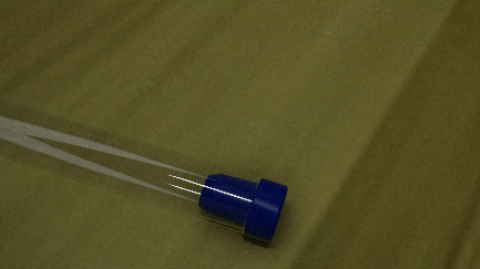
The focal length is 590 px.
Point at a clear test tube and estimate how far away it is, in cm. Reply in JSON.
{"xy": [224, 188], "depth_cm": 15.5}
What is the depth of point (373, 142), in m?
0.194
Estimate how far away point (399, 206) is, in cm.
18.0
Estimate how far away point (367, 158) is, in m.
0.189
